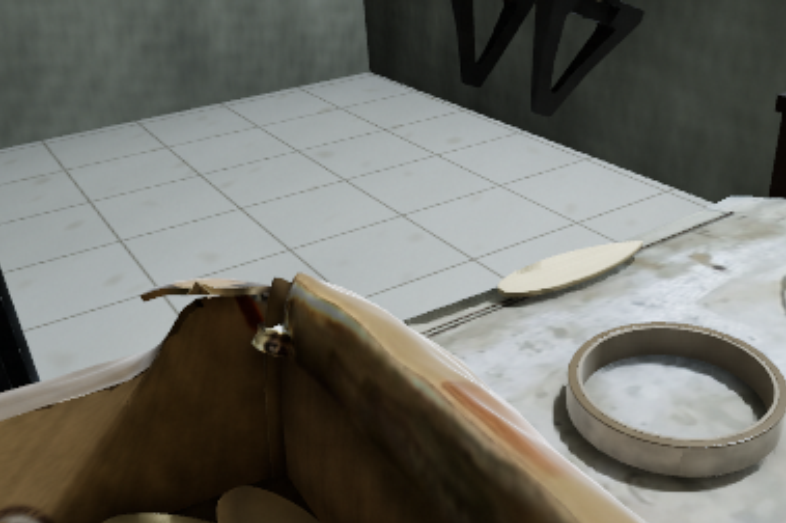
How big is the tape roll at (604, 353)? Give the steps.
Actual size: about 9.2 cm
Edge pixels: (566, 383), (785, 415)
Size in pixels = sqrt((785 - 566)^2 + (415 - 383)^2) = 221 px
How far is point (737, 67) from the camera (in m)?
1.881
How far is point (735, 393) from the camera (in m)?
0.386
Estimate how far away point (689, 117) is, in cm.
204.0
